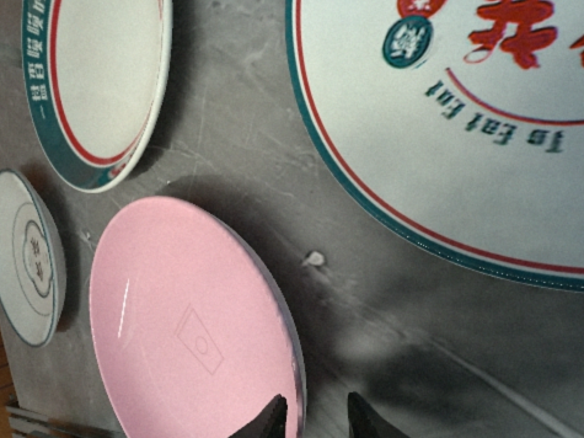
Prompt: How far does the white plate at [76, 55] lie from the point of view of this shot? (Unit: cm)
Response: 25.3cm

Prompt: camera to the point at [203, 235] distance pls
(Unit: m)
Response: 0.180m

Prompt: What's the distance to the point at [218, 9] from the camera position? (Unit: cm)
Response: 17.5cm

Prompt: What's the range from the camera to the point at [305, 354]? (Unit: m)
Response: 0.150m

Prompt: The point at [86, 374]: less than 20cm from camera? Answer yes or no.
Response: no

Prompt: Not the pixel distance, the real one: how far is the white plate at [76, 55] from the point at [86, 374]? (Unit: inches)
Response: 12.4in

